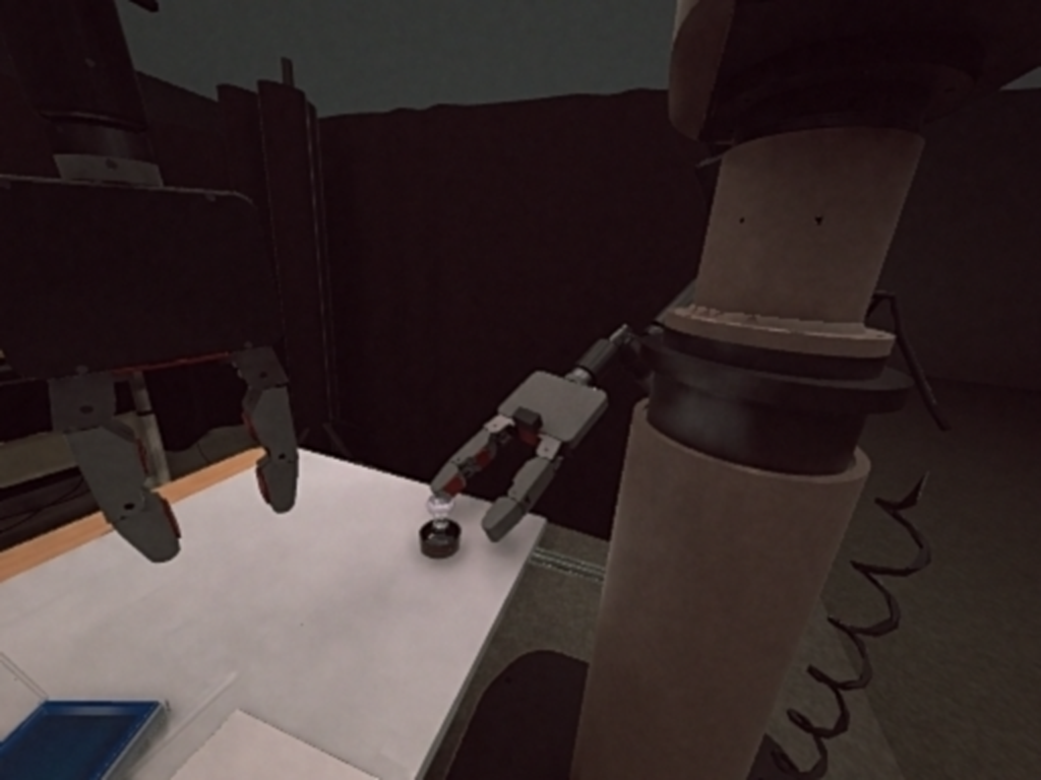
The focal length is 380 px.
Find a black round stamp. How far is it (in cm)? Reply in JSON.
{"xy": [442, 535], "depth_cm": 48.3}
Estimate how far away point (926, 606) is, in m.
1.244
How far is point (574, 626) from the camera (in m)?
1.080
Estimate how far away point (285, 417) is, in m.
0.339
